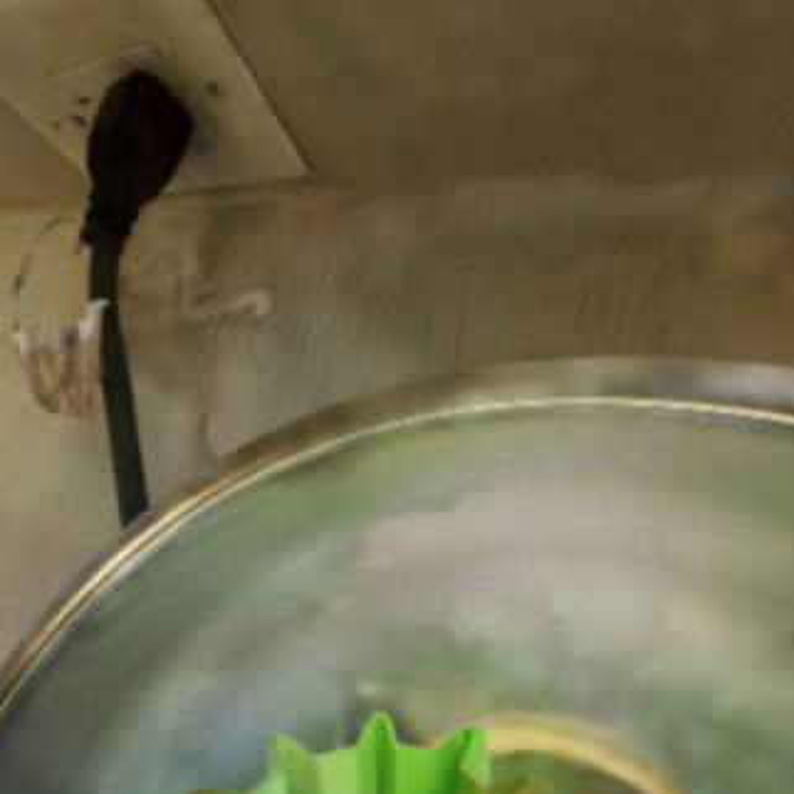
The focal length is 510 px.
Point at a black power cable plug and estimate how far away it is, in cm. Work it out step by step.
Location: (117, 162)
Opposite edges: (84, 244), (163, 87)
Span in the image = sqrt((163 - 84)^2 + (244 - 87)^2) = 176 px
Actual span: about 6.0 cm
Depth = focal length * actual span / span in the image = 510 * 6.0 / 176 = 17.4 cm
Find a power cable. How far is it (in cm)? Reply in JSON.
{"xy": [124, 453], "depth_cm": 15.4}
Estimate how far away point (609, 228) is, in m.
0.16
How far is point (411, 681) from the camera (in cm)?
12.4
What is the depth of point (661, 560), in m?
0.09
